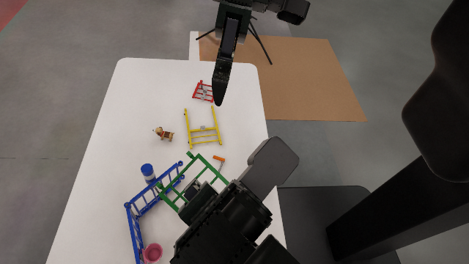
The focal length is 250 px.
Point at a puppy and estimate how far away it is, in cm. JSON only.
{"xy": [157, 131], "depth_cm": 80.9}
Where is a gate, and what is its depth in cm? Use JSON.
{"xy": [201, 128], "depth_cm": 87.0}
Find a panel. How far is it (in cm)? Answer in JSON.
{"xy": [169, 202], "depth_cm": 47.0}
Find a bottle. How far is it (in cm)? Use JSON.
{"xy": [149, 171], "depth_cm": 60.8}
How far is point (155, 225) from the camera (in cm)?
67.8
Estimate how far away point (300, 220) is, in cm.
120.5
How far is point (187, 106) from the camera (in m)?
0.946
